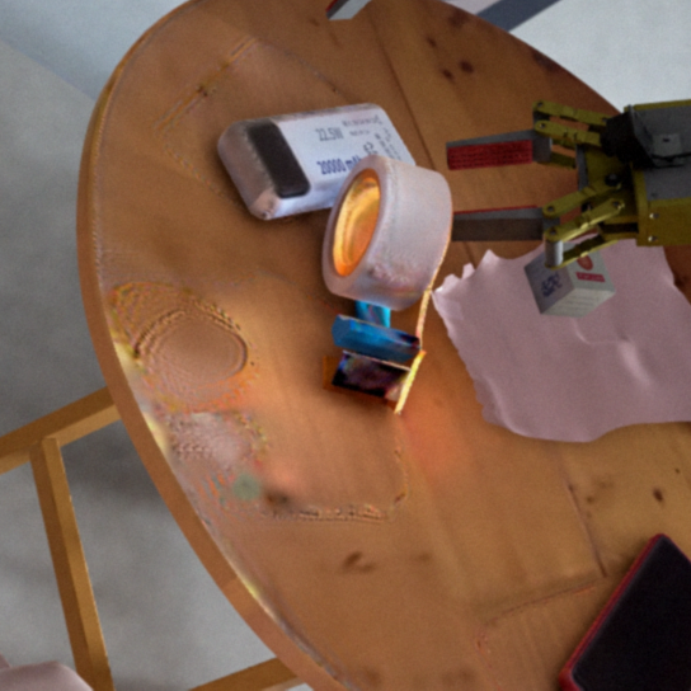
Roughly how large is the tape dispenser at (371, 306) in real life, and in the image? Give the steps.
True size ≈ 15.5 cm
Edge pixels: (352, 397), (403, 161)
Size in pixels = √((403 - 352)² + (397 - 161)²) = 241 px
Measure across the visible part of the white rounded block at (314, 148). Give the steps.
True size ≈ 7.1 cm
Edge pixels: (307, 112), (326, 208)
Size in pixels = √((326 - 307)² + (208 - 112)²) = 98 px
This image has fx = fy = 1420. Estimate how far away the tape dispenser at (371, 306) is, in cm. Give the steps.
Distance = focal length · true size / size in pixels = 1420 · 15.5 / 241 = 91.3 cm
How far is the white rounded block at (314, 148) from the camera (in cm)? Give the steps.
Distance = focal length · true size / size in pixels = 1420 · 7.1 / 98 = 102.9 cm
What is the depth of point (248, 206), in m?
0.959
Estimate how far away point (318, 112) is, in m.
1.005
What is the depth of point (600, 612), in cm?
92.3
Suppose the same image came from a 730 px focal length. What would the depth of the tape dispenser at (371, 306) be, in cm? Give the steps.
Distance = focal length · true size / size in pixels = 730 · 15.5 / 241 = 47.0 cm
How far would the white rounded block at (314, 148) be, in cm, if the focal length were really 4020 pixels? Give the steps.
Distance = focal length · true size / size in pixels = 4020 · 7.1 / 98 = 291.2 cm
